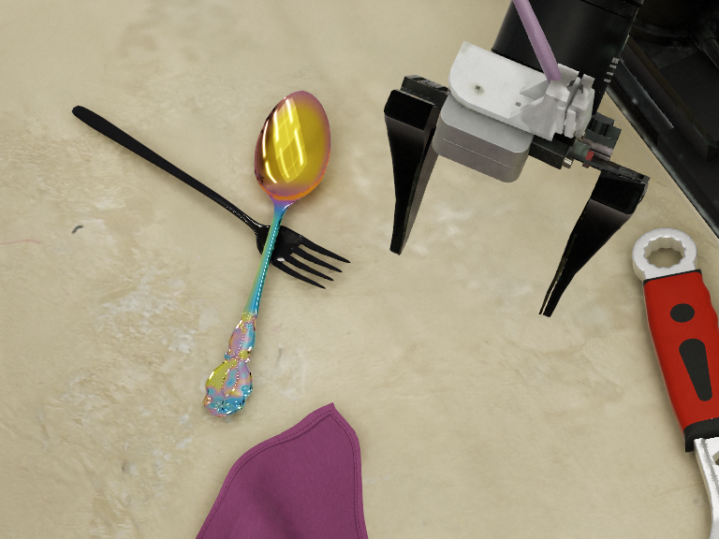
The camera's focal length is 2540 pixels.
**How far from the camera would you say the black fork at <83, 116> is? No need to be exact.**
1.5 m

**What's the range from the camera to the iridescent rainbow spoon at <282, 140>? No need to be exact.**
1.4 m

**Would you say the surface at <201, 248> lies more than 3.4 m from where the camera is? Write 1 for yes and 0 for no.**
0

